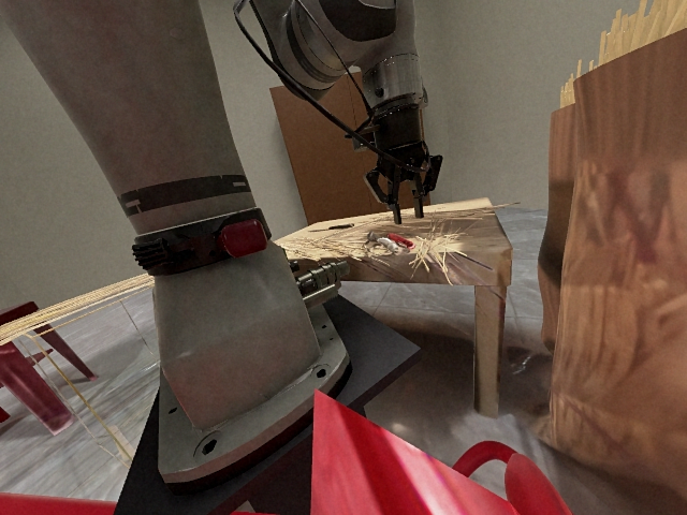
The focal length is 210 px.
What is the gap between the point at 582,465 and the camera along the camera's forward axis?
352mm

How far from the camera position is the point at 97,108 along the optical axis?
0.141 m

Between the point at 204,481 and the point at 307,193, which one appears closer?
the point at 204,481

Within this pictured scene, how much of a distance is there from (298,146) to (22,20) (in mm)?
2078

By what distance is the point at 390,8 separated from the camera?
24.3 cm

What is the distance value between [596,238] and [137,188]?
0.498 m

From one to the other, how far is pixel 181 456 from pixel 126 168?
0.201m

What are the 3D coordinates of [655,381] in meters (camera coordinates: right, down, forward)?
(0.365, 0.145, 0.245)

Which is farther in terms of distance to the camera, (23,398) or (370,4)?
(23,398)

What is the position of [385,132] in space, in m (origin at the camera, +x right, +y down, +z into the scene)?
(0.066, -0.193, 0.323)

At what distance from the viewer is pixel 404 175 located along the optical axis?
0.359m

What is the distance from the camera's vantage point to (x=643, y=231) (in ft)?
0.739

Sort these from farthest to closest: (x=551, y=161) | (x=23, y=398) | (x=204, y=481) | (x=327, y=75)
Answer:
1. (x=23, y=398)
2. (x=551, y=161)
3. (x=327, y=75)
4. (x=204, y=481)

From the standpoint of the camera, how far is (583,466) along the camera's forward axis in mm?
351

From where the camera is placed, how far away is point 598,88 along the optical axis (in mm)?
226

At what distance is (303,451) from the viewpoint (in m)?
0.142

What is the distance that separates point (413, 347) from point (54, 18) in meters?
0.321

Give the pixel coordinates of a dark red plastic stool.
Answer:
(17, 383)
